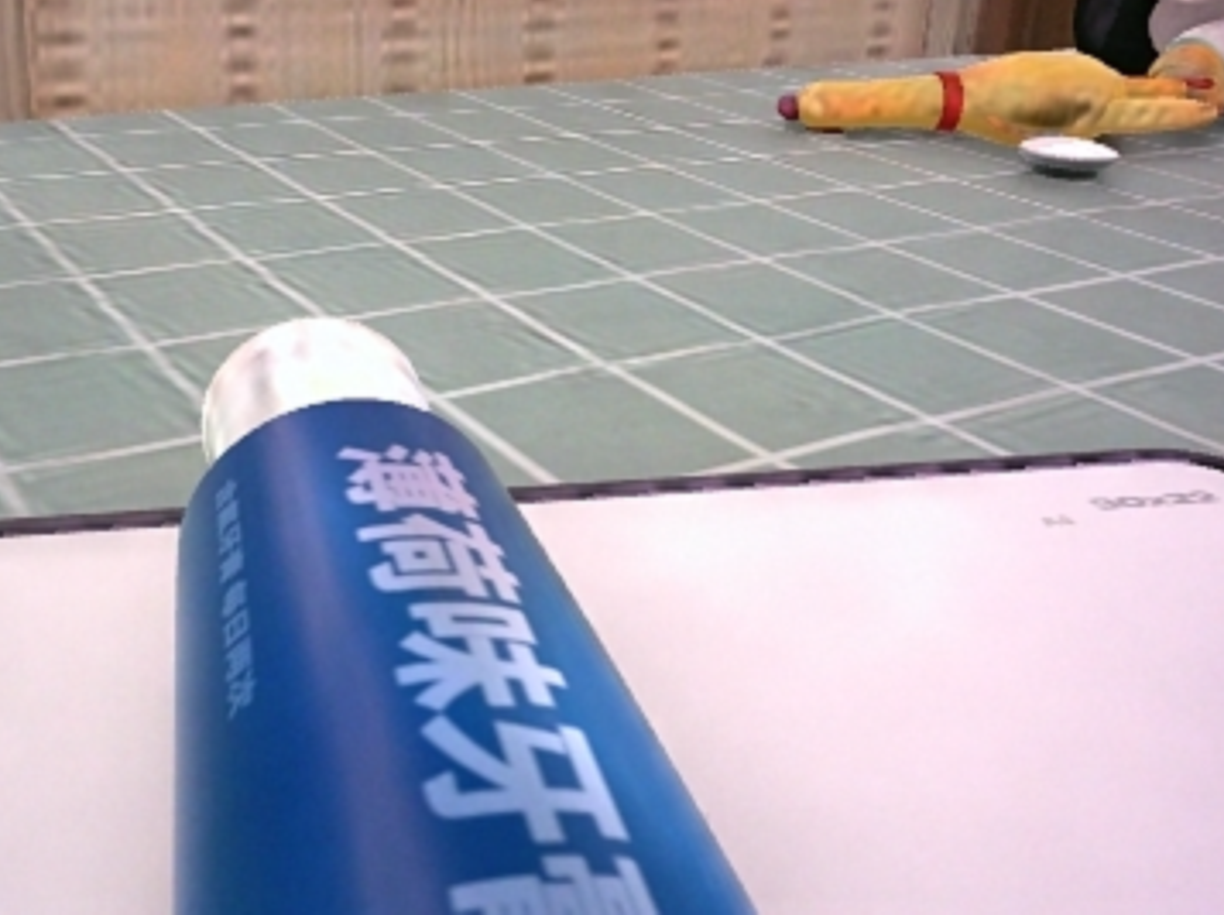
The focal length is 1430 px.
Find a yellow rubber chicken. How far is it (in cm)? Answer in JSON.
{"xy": [985, 104], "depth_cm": 47.9}
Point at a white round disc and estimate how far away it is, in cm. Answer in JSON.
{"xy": [1085, 159], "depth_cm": 43.3}
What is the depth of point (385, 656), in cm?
10.7
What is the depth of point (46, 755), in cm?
14.4
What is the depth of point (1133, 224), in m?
0.39
